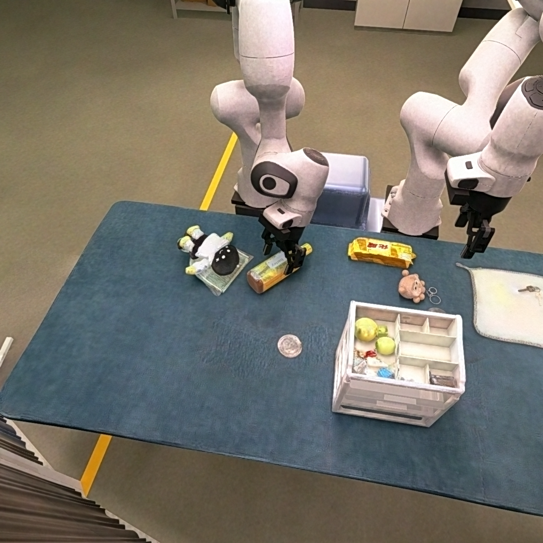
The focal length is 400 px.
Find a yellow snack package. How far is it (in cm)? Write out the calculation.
Pixel: (384, 254)
Opposite edges: (348, 246), (414, 257)
Apparent span = √((414 − 348)² + (257 − 246)²) = 67 px
Physical span ≈ 19.3 cm
Distance from the camera = focal length × physical span / apparent span = 400 × 19.3 / 67 = 115.2 cm
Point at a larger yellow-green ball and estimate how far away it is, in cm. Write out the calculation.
Pixel: (369, 330)
Opposite edges: (365, 317), (365, 341)
Apparent span = 341 − 317 = 24 px
Physical span ≈ 4.7 cm
Distance from the camera = focal length × physical span / apparent span = 400 × 4.7 / 24 = 78.3 cm
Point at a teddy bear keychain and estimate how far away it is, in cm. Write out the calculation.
Pixel: (412, 289)
Opposite edges: (399, 281), (424, 291)
Apparent span = √((424 − 399)² + (291 − 281)²) = 27 px
Physical span ≈ 7.2 cm
Distance from the camera = focal length × physical span / apparent span = 400 × 7.2 / 27 = 106.7 cm
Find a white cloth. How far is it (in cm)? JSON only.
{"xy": [519, 322], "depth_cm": 105.6}
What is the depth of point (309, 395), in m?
0.94
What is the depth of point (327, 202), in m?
1.39
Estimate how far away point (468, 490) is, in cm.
82.2
